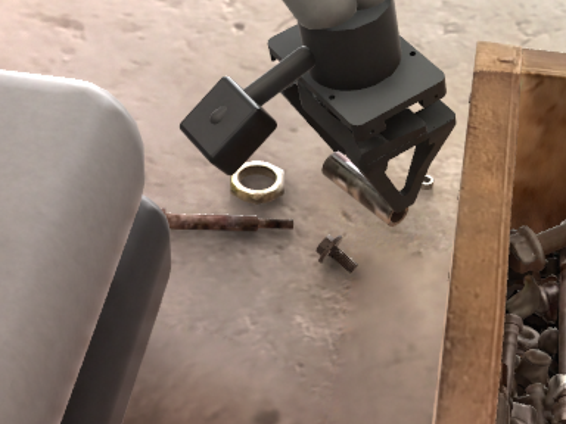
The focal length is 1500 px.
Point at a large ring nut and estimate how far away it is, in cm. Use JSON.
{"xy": [279, 181], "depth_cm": 98.4}
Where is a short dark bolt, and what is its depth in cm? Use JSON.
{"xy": [344, 259], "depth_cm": 93.1}
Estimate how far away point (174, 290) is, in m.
0.917
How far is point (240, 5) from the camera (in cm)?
114.9
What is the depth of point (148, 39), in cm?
110.9
